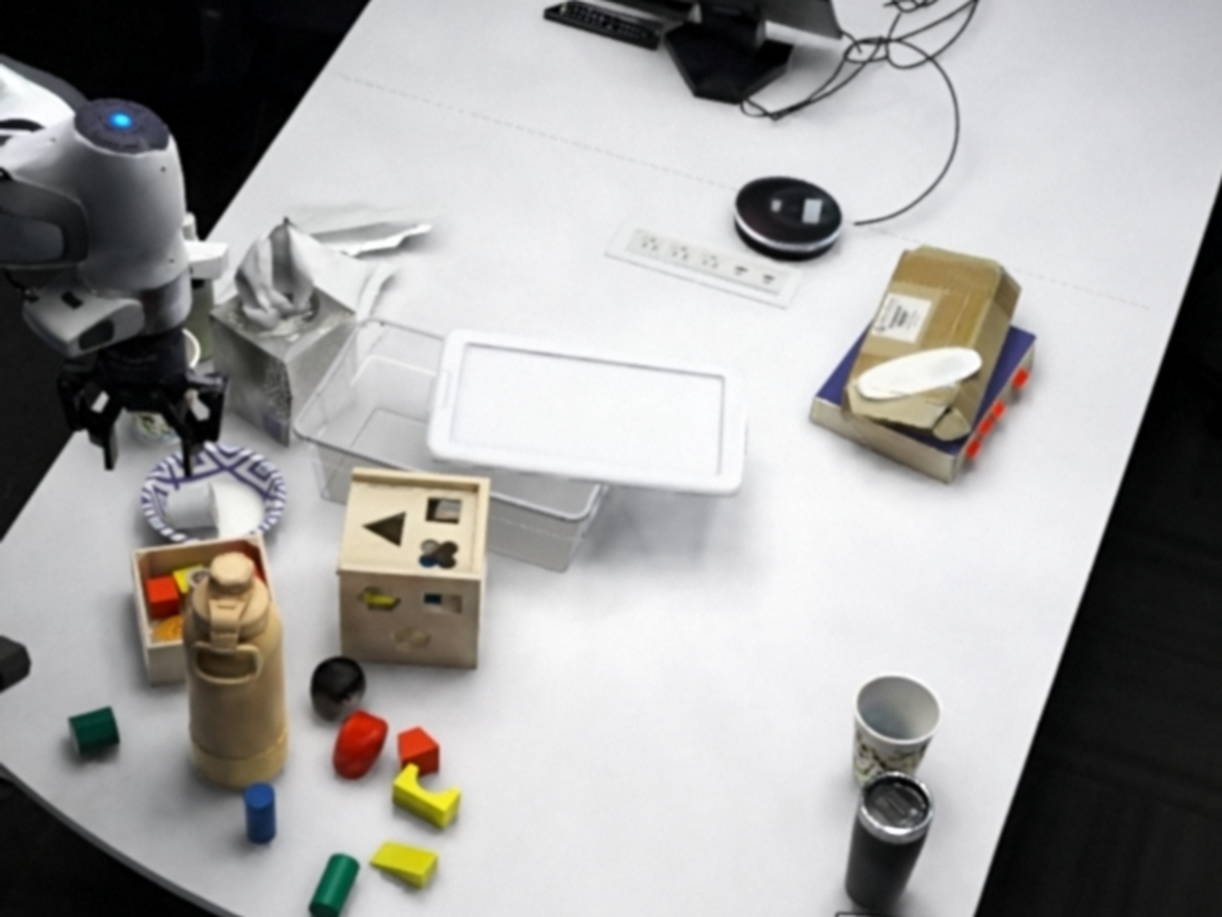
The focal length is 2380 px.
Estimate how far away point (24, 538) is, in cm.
248.9
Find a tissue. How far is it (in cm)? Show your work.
Location: (285, 269)
Opposite edges: (249, 319), (307, 233)
Size in pixels = sqrt((307 - 249)**2 + (319 - 233)**2) = 104 px
Physical size ~ 11.0 cm
Depth = focal length * physical size / size in pixels = 2380 * 11.0 / 104 = 251.7 cm
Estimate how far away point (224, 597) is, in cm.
215.7
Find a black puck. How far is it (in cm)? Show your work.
Location: (794, 204)
Opposite edges: (734, 219), (842, 219)
Size in pixels = 842 - 734 = 108 px
Physical size ~ 13.6 cm
Depth = focal length * physical size / size in pixels = 2380 * 13.6 / 108 = 299.7 cm
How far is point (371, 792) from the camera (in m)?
2.335
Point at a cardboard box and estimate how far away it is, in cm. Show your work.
Location: (958, 312)
Opposite edges: (873, 320), (994, 365)
Size in pixels = sqrt((994 - 873)**2 + (365 - 320)**2) = 129 px
Physical size ~ 15.0 cm
Depth = focal length * physical size / size in pixels = 2380 * 15.0 / 129 = 276.7 cm
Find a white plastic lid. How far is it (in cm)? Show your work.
Location: (549, 384)
Opposite edges: (428, 394), (746, 433)
Size in pixels = sqrt((746 - 428)**2 + (433 - 394)**2) = 320 px
Physical size ~ 34.0 cm
Depth = focal length * physical size / size in pixels = 2380 * 34.0 / 320 = 252.9 cm
